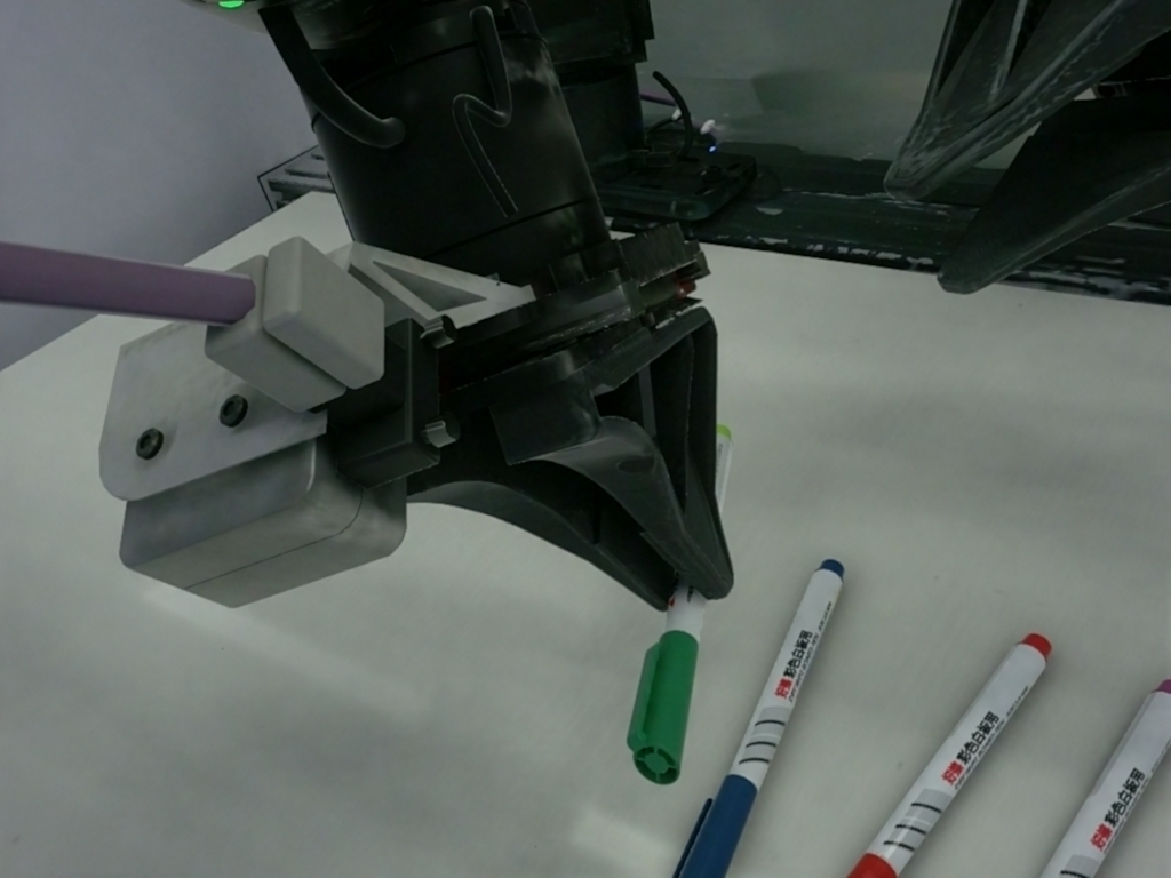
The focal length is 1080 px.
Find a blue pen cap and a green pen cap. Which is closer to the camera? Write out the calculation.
Blue pen cap: pixel (726, 807), depth ≈ 31.5 cm
Green pen cap: pixel (660, 751), depth ≈ 25.8 cm
Compare the depths: 25.8 < 31.5
Closer to the camera: green pen cap
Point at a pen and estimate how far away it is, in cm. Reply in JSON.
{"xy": [1017, 680], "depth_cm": 33.6}
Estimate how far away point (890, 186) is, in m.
0.32
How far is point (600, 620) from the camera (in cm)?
40.3
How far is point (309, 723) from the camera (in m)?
0.39
